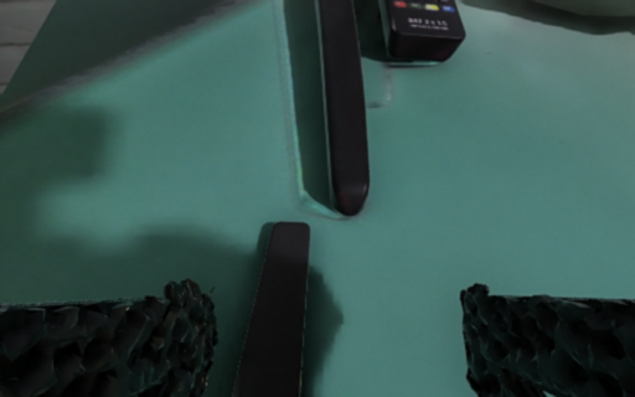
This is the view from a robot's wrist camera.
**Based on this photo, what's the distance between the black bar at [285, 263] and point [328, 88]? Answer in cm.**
9 cm

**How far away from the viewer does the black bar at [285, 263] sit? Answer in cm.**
11 cm

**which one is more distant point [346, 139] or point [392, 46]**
point [392, 46]

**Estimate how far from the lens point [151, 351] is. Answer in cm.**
5 cm

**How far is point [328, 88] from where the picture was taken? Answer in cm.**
15 cm

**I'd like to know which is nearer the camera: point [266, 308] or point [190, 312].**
point [190, 312]

